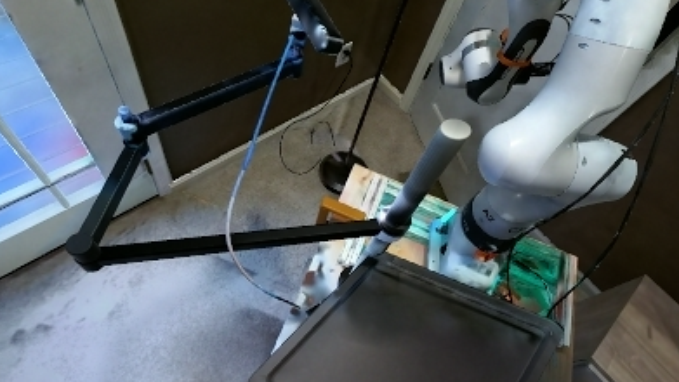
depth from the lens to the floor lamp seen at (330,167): Roughly 182.3 cm
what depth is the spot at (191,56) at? Roughly 121.6 cm
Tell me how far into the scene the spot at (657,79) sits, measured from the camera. Roughly 115.9 cm
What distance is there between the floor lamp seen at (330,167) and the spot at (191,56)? Roughly 77.2 cm
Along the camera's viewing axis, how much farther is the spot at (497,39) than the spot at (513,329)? Roughly 22.9 cm
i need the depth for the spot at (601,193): Roughly 64.6 cm
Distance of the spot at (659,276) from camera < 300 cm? Yep
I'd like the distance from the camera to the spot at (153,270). Roughly 154.2 cm
